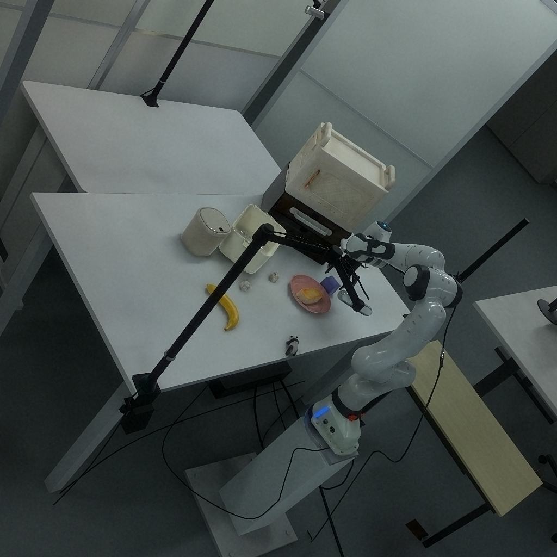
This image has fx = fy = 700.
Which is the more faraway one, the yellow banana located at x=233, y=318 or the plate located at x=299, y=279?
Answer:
The plate is more distant.
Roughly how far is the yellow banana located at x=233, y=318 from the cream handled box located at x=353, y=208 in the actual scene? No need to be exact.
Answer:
Around 0.8 meters.
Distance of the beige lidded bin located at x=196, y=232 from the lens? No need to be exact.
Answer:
Estimated at 2.5 meters.
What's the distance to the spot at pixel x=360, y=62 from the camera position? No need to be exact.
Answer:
I'd say 3.5 meters.
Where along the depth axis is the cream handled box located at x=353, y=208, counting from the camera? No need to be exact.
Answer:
It's 2.9 meters away.
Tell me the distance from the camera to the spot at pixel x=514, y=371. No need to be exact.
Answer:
3.7 meters or so.
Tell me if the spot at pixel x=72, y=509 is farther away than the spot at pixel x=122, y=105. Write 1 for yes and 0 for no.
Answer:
0
